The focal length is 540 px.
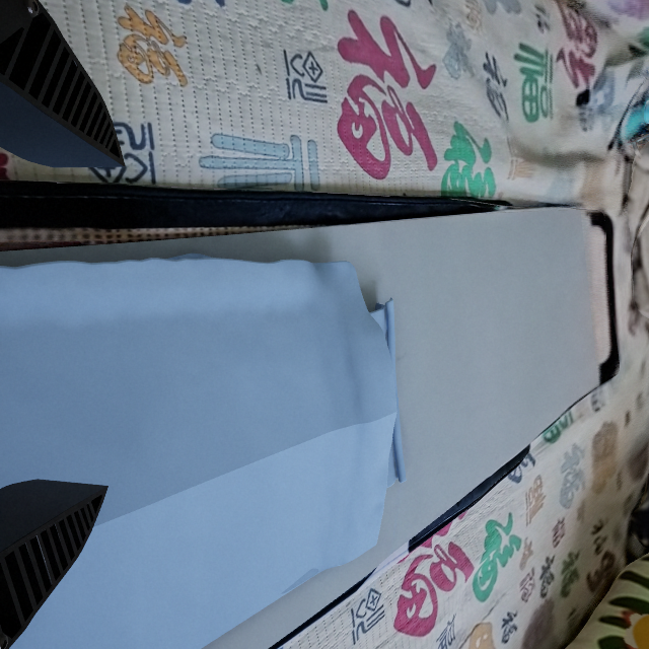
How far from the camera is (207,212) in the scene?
0.48 m

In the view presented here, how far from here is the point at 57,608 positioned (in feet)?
1.10

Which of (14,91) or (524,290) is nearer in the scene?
(14,91)

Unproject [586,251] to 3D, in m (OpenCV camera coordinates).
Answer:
(0.564, -0.156, 1.159)

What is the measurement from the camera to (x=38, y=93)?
0.12 m

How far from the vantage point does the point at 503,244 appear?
0.86 metres

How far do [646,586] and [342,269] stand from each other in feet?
3.85

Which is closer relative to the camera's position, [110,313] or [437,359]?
[110,313]

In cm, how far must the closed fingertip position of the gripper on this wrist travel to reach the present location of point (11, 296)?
18.7

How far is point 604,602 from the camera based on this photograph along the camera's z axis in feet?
3.99

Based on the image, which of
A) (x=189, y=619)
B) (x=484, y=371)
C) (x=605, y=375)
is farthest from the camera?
(x=605, y=375)

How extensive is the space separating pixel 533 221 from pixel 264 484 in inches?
28.37

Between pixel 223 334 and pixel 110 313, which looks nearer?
pixel 110 313

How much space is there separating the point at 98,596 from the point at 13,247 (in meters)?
0.24

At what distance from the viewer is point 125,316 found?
1.242ft

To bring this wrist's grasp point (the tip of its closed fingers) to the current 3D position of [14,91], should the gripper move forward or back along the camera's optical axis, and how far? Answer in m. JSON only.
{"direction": "back", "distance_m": 0.068}

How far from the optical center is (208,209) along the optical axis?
0.48 meters

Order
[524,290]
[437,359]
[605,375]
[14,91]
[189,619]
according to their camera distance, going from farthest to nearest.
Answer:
[605,375] → [524,290] → [437,359] → [189,619] → [14,91]

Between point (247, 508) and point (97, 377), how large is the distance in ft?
0.56

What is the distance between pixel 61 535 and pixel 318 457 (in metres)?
0.38

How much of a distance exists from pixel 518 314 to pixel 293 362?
555mm

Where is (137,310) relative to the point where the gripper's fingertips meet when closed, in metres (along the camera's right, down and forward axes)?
(-0.064, -0.010, 0.204)

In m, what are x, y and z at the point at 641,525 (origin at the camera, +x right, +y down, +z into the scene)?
(0.840, 0.534, 1.427)

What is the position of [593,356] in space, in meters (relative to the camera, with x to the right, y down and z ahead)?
(0.591, 0.070, 1.183)

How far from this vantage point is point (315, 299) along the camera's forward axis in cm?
51.6

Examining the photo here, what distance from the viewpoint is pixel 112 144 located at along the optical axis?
0.15 meters

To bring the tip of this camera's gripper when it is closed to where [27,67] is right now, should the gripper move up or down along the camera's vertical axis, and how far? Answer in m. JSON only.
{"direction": "up", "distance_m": 0.056}
